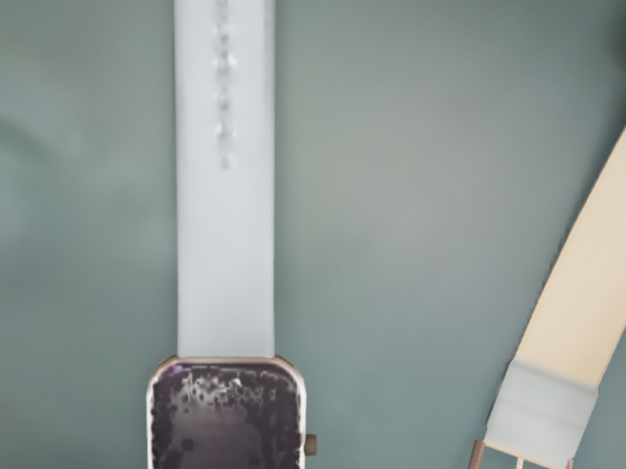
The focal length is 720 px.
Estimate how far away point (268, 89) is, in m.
0.15
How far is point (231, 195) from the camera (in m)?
0.15
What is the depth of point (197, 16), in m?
0.14
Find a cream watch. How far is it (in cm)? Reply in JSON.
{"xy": [596, 246], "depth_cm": 15.5}
